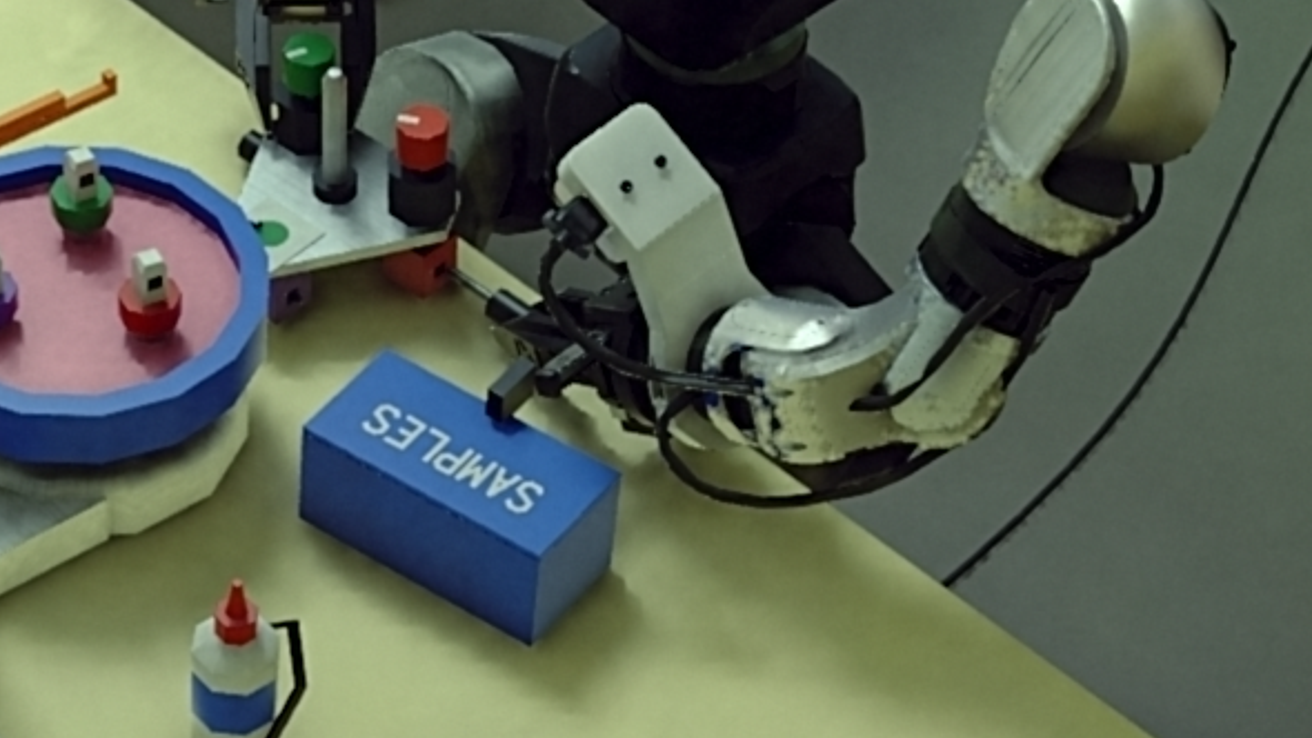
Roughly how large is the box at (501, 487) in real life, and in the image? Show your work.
Actual size ≈ 12.8 cm
Endpoints: (336, 395), (613, 550)
Size in pixels = √((613 - 336)² + (550 - 395)²) = 317 px
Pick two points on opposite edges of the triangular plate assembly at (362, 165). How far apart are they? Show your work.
Actual size ≈ 9.4 cm
Endpoints: (245, 185), (453, 150)
Size in pixels = √((453 - 245)² + (185 - 150)²) = 211 px
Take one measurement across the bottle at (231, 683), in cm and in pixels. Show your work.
Actual size ≈ 4.4 cm
Endpoints: (191, 682), (306, 685)
Size in pixels = √((306 - 191)² + (685 - 682)²) = 115 px
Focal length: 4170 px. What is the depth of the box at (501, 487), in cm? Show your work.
Depth = focal length · actual size / size in pixels = 4170 · 12.8 / 317 = 168.4 cm
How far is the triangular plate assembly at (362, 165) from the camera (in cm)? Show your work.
Depth = focal length · actual size / size in pixels = 4170 · 9.4 / 211 = 185.8 cm
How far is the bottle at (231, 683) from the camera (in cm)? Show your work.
Depth = focal length · actual size / size in pixels = 4170 · 4.4 / 115 = 159.5 cm
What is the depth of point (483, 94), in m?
2.041
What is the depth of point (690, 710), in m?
1.643
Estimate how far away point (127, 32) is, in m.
1.925
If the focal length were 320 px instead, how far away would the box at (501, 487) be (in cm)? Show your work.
Depth = focal length · actual size / size in pixels = 320 · 12.8 / 317 = 12.9 cm
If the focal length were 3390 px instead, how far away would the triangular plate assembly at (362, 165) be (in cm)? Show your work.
Depth = focal length · actual size / size in pixels = 3390 · 9.4 / 211 = 151.0 cm
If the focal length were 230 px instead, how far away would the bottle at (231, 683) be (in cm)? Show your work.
Depth = focal length · actual size / size in pixels = 230 · 4.4 / 115 = 8.8 cm
